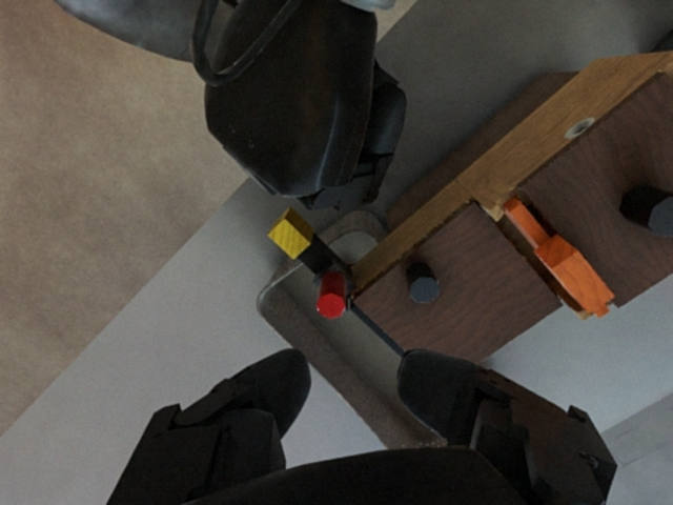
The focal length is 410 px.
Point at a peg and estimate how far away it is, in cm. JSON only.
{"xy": [329, 303], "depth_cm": 20.9}
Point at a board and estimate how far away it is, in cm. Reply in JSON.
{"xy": [588, 281], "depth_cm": 16.8}
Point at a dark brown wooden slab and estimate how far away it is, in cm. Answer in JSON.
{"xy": [469, 258], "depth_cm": 21.4}
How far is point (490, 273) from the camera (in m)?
0.217
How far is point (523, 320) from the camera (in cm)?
22.7
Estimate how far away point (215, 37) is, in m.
0.495
